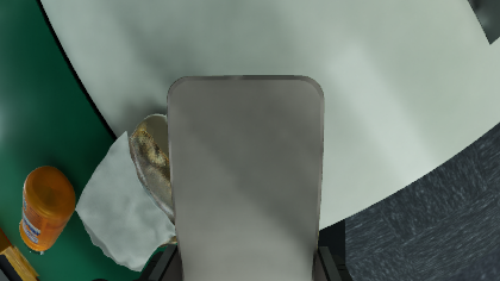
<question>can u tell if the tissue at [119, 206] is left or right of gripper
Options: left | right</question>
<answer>left</answer>
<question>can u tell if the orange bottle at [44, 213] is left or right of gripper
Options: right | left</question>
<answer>left</answer>
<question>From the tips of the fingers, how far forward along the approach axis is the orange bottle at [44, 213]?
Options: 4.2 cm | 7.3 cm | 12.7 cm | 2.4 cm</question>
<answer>12.7 cm</answer>
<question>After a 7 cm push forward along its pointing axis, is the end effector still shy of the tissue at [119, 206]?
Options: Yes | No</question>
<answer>Yes</answer>
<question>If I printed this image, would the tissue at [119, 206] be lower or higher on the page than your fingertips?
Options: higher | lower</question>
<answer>higher</answer>
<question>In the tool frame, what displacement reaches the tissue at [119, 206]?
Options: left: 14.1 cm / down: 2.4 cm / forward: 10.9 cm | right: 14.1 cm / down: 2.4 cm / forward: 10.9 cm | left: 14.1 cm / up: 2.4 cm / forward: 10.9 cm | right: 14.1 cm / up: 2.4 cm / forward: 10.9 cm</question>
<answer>left: 14.1 cm / down: 2.4 cm / forward: 10.9 cm</answer>
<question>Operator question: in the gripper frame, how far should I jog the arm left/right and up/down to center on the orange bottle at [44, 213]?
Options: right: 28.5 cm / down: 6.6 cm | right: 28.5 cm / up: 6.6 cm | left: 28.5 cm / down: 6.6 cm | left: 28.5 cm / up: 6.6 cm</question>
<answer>left: 28.5 cm / down: 6.6 cm</answer>
